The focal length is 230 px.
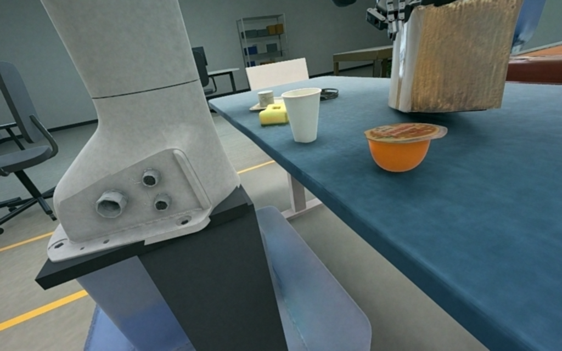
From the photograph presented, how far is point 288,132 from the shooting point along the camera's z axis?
512 mm

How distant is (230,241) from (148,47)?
0.743 feet

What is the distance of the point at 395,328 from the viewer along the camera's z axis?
807 millimetres

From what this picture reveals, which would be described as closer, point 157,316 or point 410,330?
point 157,316

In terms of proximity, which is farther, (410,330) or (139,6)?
(410,330)

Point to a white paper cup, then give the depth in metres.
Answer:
(299, 111), 0.405 metres

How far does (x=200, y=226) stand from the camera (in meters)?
0.243

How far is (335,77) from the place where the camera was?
4.045 feet

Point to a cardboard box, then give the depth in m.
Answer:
[467, 35], 0.334 m

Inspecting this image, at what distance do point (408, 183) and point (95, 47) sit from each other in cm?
34.2

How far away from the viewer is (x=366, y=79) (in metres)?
1.034

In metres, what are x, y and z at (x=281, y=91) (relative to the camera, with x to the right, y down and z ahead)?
(0.004, -0.395, 1.064)

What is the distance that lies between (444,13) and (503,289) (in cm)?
37.3

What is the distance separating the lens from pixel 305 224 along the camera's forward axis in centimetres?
135.1

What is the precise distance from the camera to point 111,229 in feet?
0.798

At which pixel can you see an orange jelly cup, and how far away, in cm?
(389, 145), 27.0 cm

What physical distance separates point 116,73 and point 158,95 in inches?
1.37

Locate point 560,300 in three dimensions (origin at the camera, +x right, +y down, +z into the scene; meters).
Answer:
(0.177, 0.080, 0.144)

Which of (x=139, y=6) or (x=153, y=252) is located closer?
(x=139, y=6)

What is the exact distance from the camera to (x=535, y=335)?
0.130 metres
